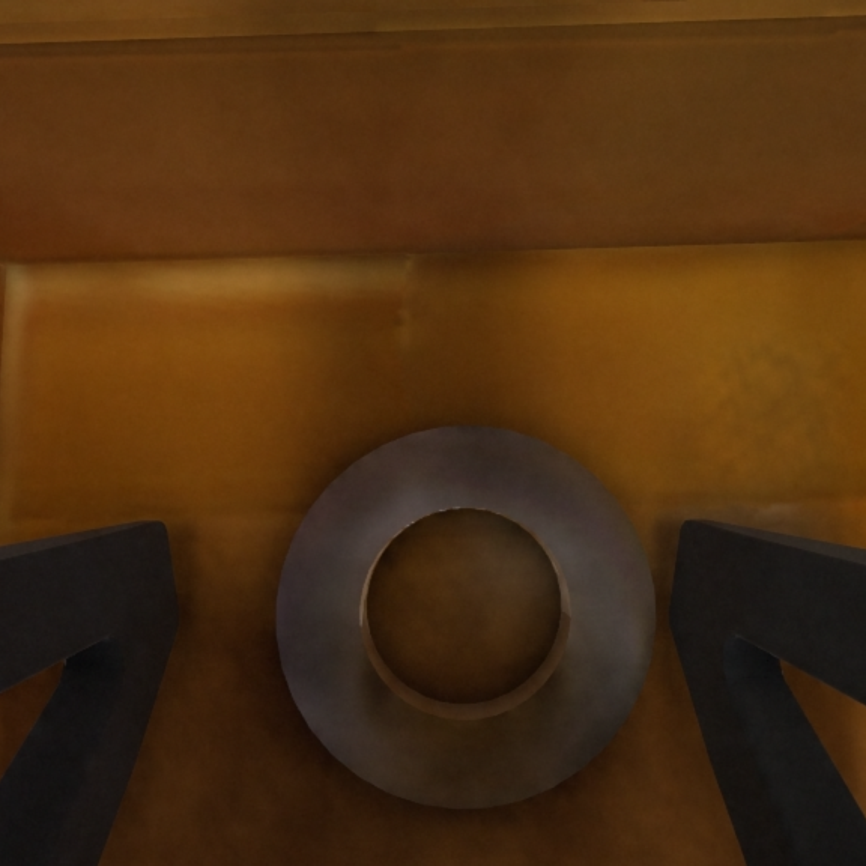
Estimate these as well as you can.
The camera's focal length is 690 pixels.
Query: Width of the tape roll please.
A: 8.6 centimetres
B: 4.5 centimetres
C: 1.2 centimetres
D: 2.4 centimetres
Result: B
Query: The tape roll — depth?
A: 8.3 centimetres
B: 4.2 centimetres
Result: A
